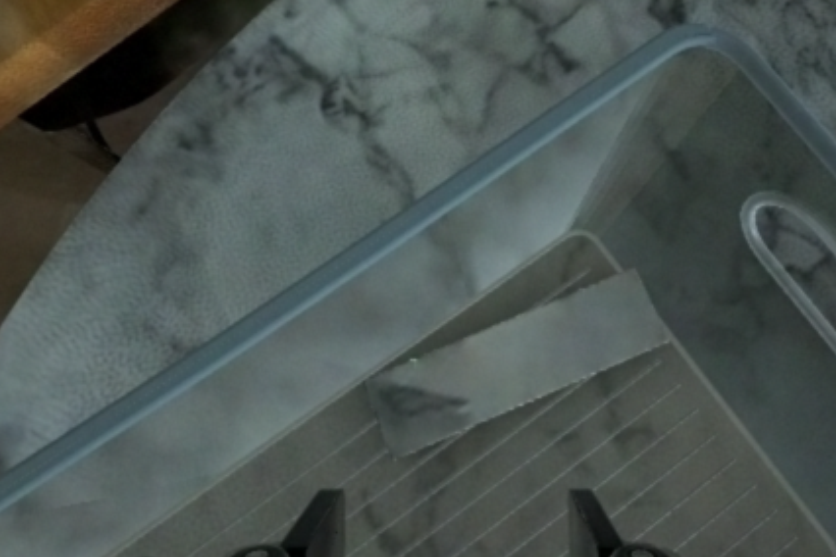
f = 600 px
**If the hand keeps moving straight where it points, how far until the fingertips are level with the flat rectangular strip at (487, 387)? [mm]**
24 millimetres

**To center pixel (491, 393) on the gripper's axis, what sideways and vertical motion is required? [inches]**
0.4 inches to the right, 1.1 inches up

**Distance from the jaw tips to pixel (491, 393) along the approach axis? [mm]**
23 millimetres

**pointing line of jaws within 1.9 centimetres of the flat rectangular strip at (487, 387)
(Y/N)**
N

